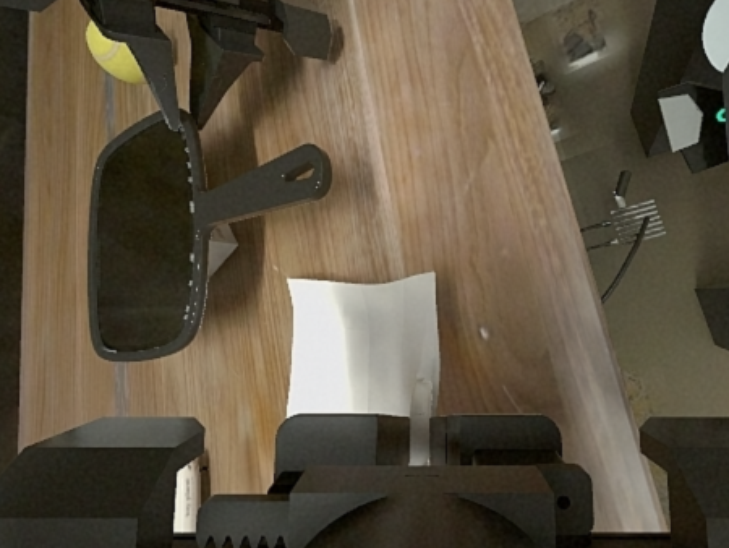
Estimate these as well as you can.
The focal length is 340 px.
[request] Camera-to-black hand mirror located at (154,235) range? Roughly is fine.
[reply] about 29 cm
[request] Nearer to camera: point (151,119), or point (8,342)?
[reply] point (151,119)
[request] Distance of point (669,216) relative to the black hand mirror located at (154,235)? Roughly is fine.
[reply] about 106 cm
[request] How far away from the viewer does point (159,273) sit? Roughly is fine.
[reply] about 28 cm
